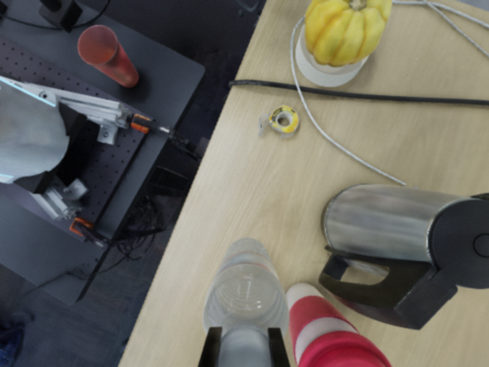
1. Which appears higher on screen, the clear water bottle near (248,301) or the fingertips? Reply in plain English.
The clear water bottle near (248,301) is higher in the image.
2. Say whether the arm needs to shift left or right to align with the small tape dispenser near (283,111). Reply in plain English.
Right.
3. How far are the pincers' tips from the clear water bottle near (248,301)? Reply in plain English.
About 20 millimetres straight-line.
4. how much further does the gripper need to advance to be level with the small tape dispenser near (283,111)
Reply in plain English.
The small tape dispenser near (283,111): 226 millimetres.
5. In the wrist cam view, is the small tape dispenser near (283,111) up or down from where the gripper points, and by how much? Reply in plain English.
Roughly 248 millimetres up.
